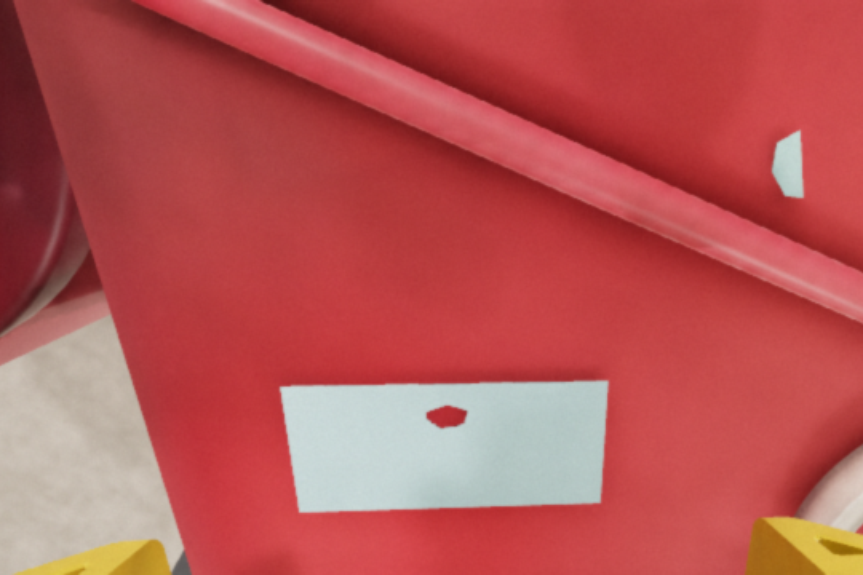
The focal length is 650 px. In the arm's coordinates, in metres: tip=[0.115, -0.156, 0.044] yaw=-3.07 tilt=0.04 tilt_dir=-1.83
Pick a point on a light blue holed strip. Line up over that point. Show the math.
Light blue holed strip: pixel (371, 438)
Going straight down, the gripper lands at: (466, 419)
Error right in the picture ≈ -0.018 m
Error up in the picture ≈ -0.004 m
Picture right, in the arm's axes = (cos(yaw), sin(yaw)) = (cos(-3.07), sin(-3.07)) = (-0.997, -0.072)
Picture up, in the arm's axes = (-sin(yaw), cos(yaw)) = (0.072, -0.997)
Move = error right · picture right + error up · picture up = -0.018 · (-0.997, -0.072) + (-0.004) · (0.072, -0.997) = (0.018, 0.005) m
Target = tip + move = (0.115, -0.156) + (0.018, 0.005) = (0.133, -0.151) m
Length of the move = √(0.018² + 0.005²) = 0.019 m
Lined up before moving (within 0.02 m)? 0.019 < 0.02, so yes
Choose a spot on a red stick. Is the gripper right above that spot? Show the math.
Red stick: pixel (408, 85)
Going straight down, the gripper lands at: (466, 419)
Error right in the picture ≈ -0.008 m
Error up in the picture ≈ 0.061 m
Picture right, in the arm's axes = (cos(yaw), sin(yaw)) = (cos(-3.07), sin(-3.07)) = (-0.997, -0.072)
Picture up, in the arm's axes = (-sin(yaw), cos(yaw)) = (0.072, -0.997)
Move = error right · picture right + error up · picture up = -0.008 · (-0.997, -0.072) + 0.061 · (0.072, -0.997) = (0.012, -0.060) m
Target = tip + move = (0.115, -0.156) + (0.012, -0.060) = (0.127, -0.216) m
Length of the move = √(0.012² + (-0.060)²) = 0.061 m
Lined up (within 0.02 m)? 0.061 ≥ 0.02, so no
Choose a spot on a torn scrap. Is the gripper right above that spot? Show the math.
Torn scrap: pixel (788, 181)
Going straight down, the gripper lands at: (466, 419)
Error right in the picture ≈ 0.054 m
Error up in the picture ≈ 0.044 m
Picture right, in the arm's axes = (cos(yaw), sin(yaw)) = (cos(-3.07), sin(-3.07)) = (-0.997, -0.072)
Picture up, in the arm's axes = (-sin(yaw), cos(yaw)) = (0.072, -0.997)
Move = error right · picture right + error up · picture up = 0.054 · (-0.997, -0.072) + 0.044 · (0.072, -0.997) = (-0.051, -0.048) m
Target = tip + move = (0.115, -0.156) + (-0.051, -0.048) = (0.064, -0.204) m
Length of the move = √((-0.051)² + (-0.048)²) = 0.070 m
Lined up (within 0.02 m)? 0.070 ≥ 0.02, so no
